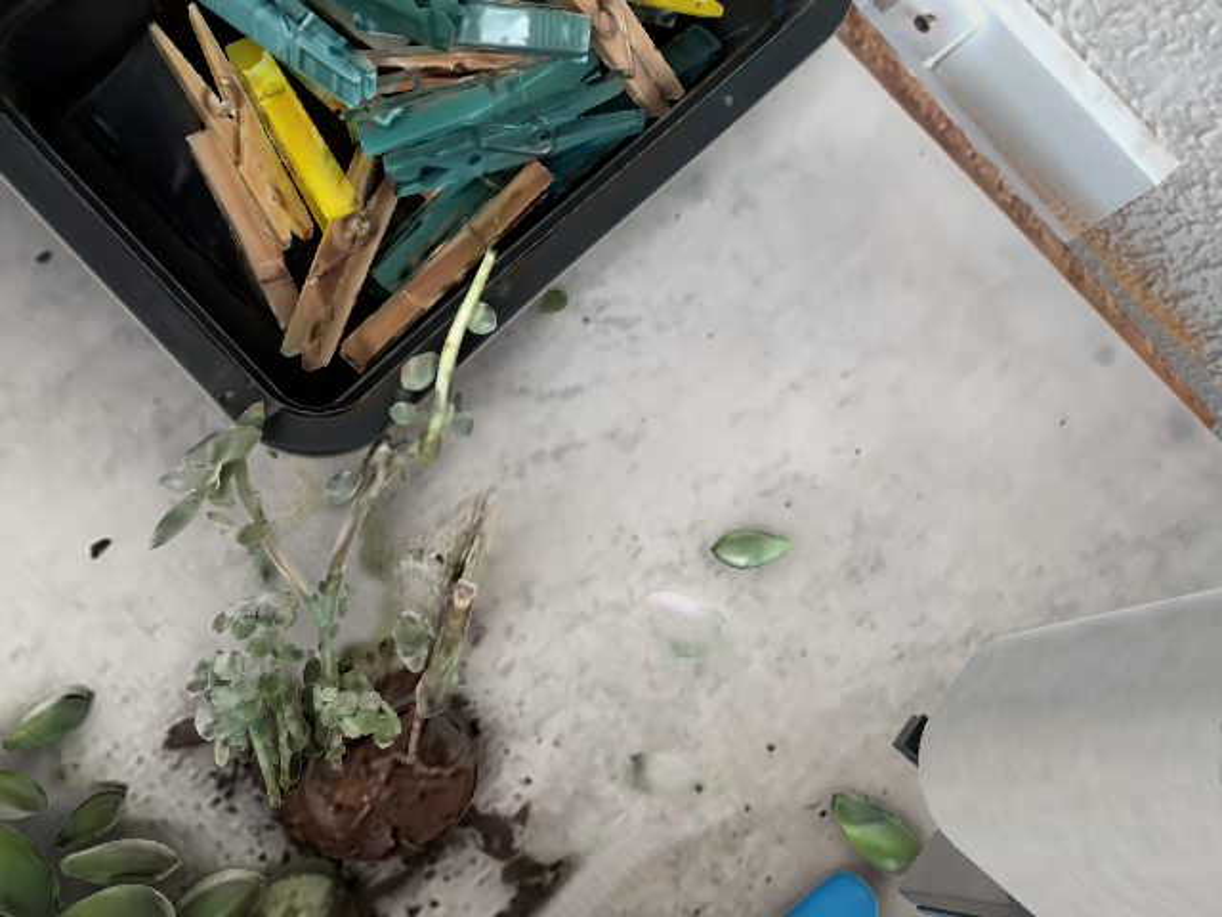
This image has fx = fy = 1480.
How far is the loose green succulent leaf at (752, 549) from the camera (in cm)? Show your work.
Physical size ≈ 2.7 cm
Opposite edges: (710, 549), (792, 549)
Size in the image = 792 − 710 = 82 px
Depth = focal length × physical size / size in the image = 1480 × 2.7 / 82 = 48.7 cm
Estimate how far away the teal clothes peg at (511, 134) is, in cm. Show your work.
Physical size ≈ 1.6 cm
Opposite edges: (503, 111), (522, 164)
Size in the image = √((522 − 503)² + (164 − 111)²) = 56 px
Depth = focal length × physical size / size in the image = 1480 × 1.6 / 56 = 42.3 cm
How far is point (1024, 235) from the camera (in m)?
0.504
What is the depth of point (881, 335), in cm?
48.6
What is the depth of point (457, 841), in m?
0.428
